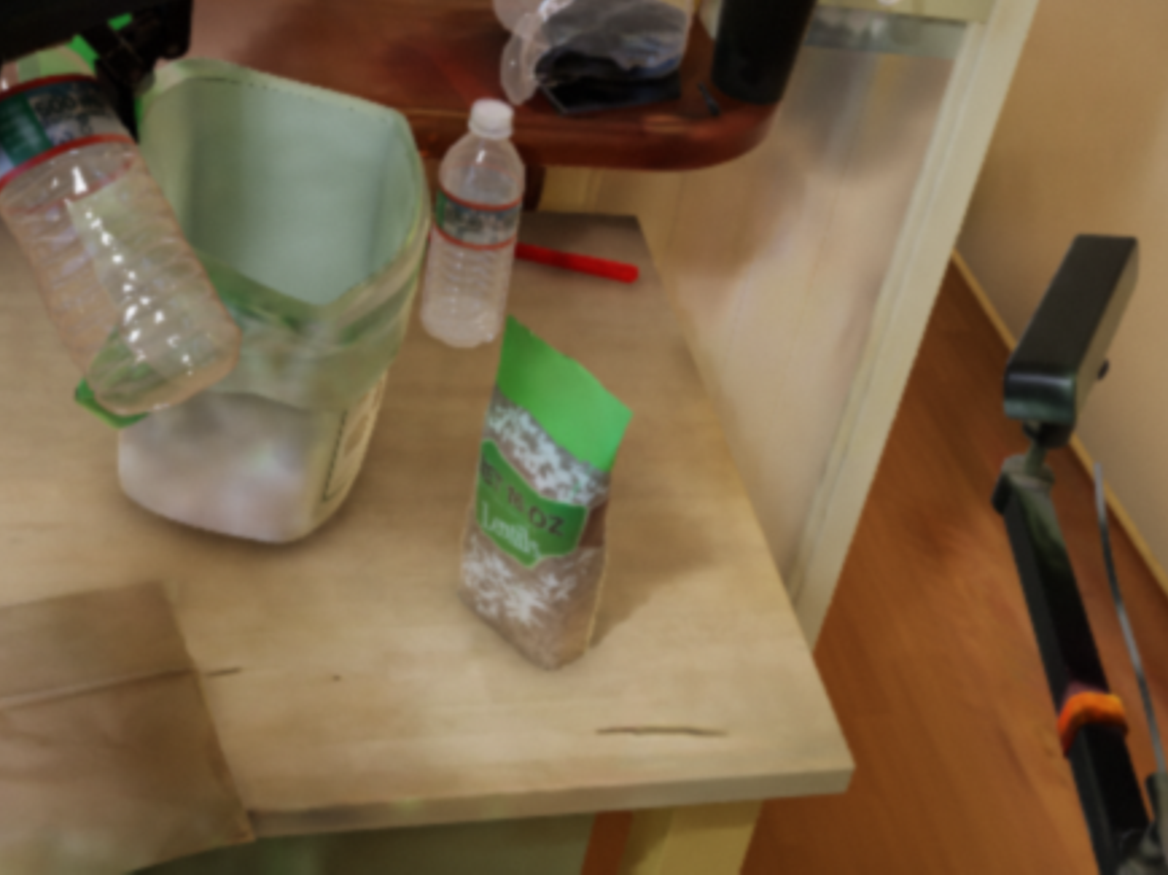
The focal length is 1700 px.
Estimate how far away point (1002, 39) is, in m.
1.601
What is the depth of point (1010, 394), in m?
0.766
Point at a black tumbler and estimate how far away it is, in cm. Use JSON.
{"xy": [754, 47], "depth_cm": 140.6}
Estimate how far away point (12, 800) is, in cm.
91.3
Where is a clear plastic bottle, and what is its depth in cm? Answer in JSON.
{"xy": [44, 157], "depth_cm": 70.4}
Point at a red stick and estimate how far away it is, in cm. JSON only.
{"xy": [523, 249], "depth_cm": 144.6}
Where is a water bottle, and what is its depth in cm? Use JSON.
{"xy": [480, 259], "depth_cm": 127.6}
